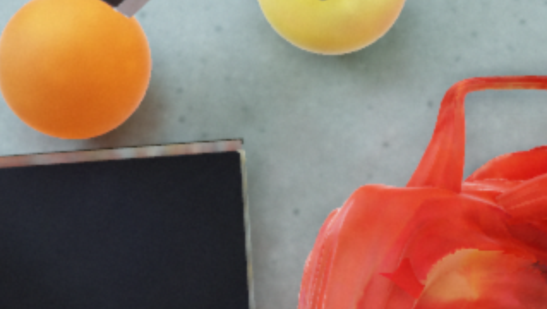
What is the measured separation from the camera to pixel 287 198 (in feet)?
2.486

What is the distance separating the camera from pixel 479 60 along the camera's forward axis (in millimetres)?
784

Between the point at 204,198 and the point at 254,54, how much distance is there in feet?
0.299

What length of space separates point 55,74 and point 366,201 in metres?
0.165

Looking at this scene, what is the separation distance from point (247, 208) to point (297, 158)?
0.135 feet

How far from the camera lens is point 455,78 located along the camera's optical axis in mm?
781

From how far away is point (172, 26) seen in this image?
797 millimetres

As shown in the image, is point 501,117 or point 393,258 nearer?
point 393,258

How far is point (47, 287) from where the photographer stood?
0.731 m

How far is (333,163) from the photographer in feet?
2.507

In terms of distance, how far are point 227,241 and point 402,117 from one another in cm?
11.7

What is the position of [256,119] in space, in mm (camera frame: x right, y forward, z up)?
(-9, 775, 19)

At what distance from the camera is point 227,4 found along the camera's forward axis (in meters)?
0.801

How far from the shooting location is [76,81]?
0.713m

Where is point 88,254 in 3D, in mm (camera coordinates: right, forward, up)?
(-93, 737, -50)

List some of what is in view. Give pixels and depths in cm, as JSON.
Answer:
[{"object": "toy orange", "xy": [59, 60], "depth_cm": 71.1}]
